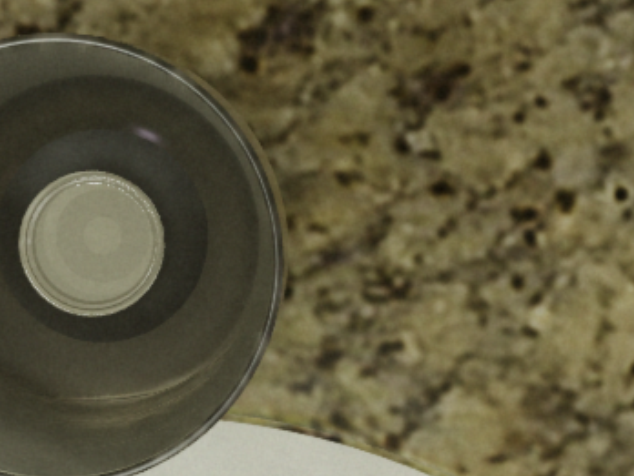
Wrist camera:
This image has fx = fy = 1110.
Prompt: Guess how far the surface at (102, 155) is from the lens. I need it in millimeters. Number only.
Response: 281

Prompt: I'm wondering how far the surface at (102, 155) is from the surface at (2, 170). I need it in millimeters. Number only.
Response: 26

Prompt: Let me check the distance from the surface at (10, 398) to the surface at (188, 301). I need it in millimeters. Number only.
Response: 57

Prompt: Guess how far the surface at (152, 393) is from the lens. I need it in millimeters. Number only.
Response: 265

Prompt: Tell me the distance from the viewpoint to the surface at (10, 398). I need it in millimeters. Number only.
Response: 243

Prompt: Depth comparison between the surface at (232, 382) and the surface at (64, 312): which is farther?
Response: surface at (64, 312)

